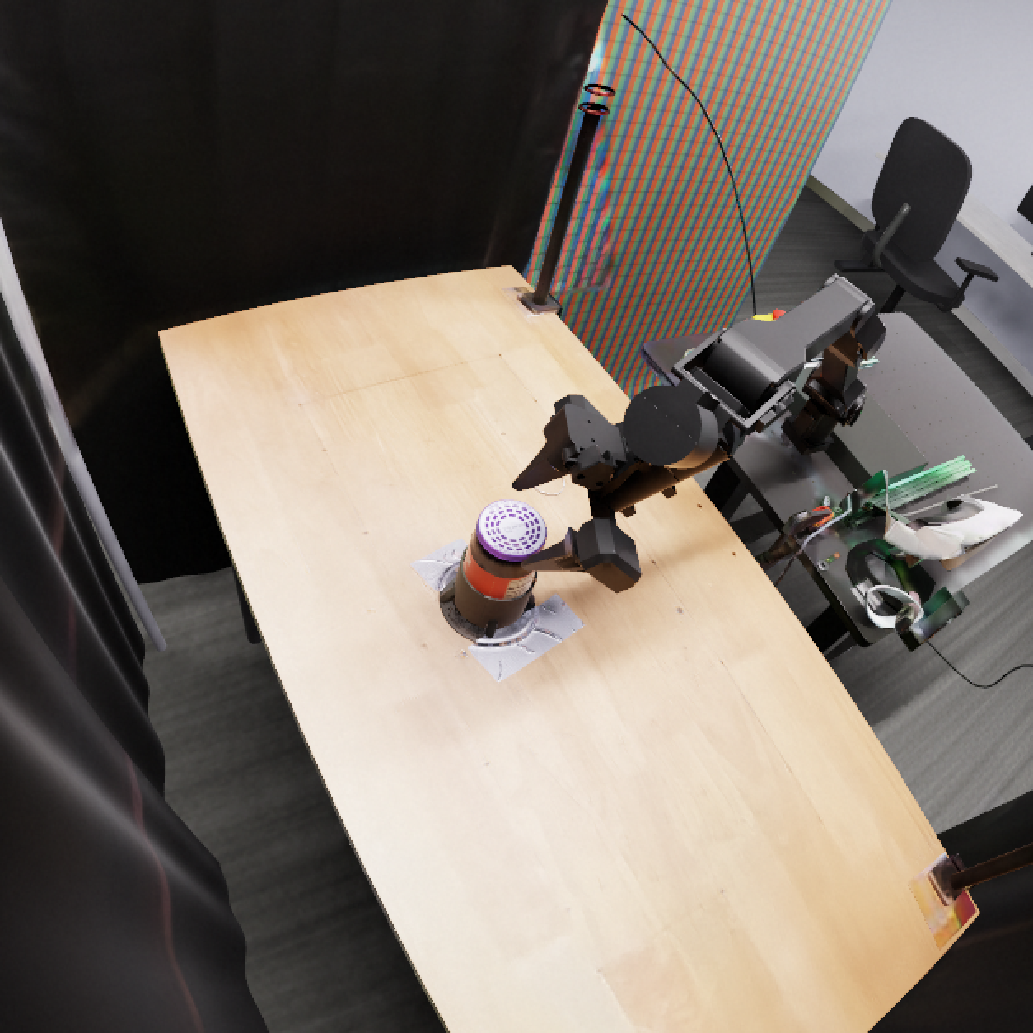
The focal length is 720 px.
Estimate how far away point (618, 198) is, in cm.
137.9
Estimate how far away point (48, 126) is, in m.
0.629
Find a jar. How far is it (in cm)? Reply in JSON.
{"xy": [503, 587], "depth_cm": 68.4}
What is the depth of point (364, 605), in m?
0.744
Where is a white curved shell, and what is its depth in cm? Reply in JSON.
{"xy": [976, 518], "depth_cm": 79.1}
